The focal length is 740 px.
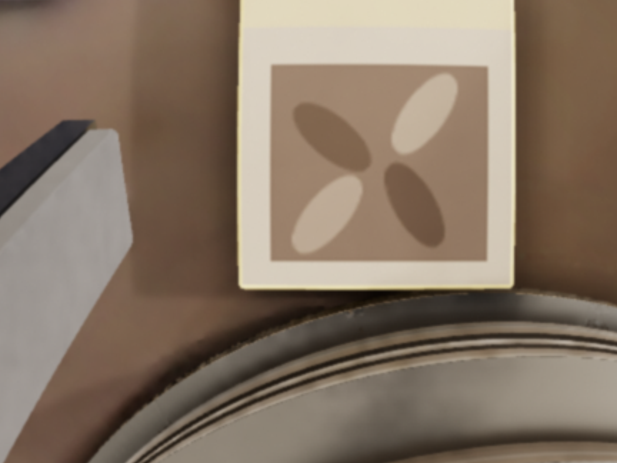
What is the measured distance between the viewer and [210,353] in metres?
0.176

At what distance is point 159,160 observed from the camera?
0.173 meters

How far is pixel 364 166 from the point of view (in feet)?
0.486

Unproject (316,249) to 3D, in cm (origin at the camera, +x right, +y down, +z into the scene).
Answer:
(0.2, 0.4, 15.0)

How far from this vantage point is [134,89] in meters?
0.173

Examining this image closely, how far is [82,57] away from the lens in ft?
0.567

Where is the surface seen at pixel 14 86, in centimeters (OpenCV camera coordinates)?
(-7.5, -3.6, 17.5)

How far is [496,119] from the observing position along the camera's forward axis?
145mm

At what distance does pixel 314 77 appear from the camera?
148mm

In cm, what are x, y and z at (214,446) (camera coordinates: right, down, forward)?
(-1.9, 4.1, 13.8)

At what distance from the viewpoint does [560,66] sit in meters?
0.165

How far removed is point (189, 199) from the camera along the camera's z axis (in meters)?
0.173
